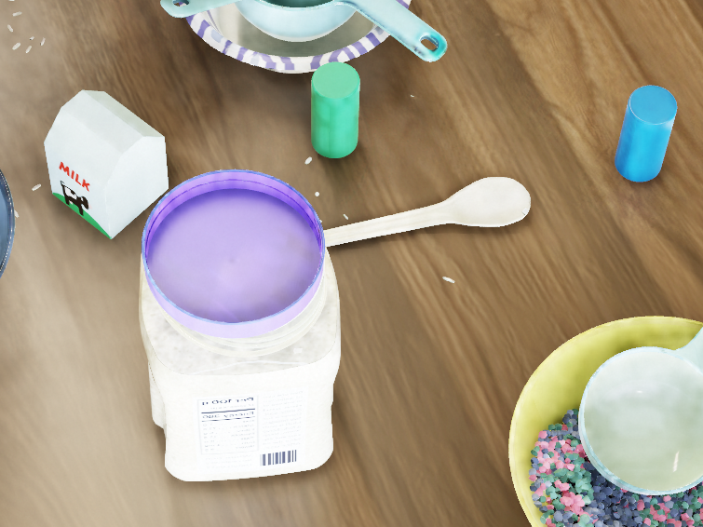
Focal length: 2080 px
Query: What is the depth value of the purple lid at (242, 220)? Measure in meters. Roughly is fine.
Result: Roughly 1.1 meters.
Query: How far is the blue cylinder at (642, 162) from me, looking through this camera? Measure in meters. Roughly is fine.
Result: Roughly 1.3 meters.
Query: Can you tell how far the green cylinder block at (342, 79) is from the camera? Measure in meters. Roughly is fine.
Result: Roughly 1.2 meters.
